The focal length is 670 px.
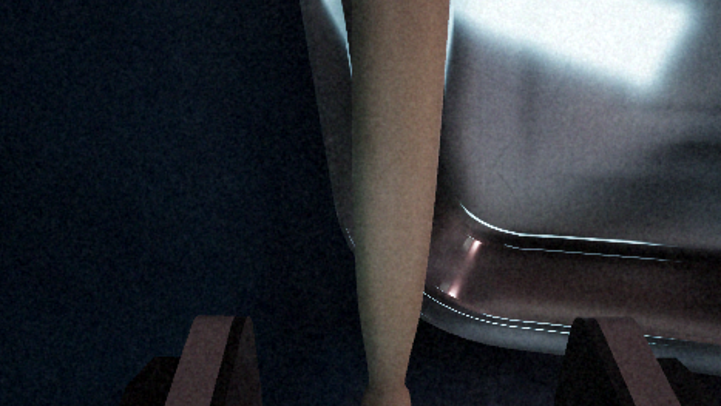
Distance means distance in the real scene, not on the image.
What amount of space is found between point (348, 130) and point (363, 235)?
21mm

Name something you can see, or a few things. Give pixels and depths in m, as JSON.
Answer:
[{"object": "wooden drumstick", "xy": [408, 152], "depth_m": 0.120}]

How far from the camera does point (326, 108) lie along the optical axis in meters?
0.133

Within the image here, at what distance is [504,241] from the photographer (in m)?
0.161

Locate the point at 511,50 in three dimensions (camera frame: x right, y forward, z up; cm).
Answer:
(3.0, 13.4, 3.0)

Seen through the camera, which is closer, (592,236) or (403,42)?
(403,42)

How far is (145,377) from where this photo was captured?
0.082m

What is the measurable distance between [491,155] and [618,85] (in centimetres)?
3.0

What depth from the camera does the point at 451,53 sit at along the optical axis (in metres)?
0.138

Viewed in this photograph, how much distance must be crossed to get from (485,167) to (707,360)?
0.064 metres

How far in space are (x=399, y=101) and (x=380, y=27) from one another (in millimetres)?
13

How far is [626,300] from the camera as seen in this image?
0.489 ft

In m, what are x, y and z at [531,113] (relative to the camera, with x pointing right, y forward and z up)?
(0.036, 0.140, 0.019)

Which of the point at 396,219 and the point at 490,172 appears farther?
the point at 490,172

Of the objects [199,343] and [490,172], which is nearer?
[199,343]

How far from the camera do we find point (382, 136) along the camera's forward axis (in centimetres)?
11.9

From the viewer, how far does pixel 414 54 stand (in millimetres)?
111

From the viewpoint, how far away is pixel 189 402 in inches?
2.91
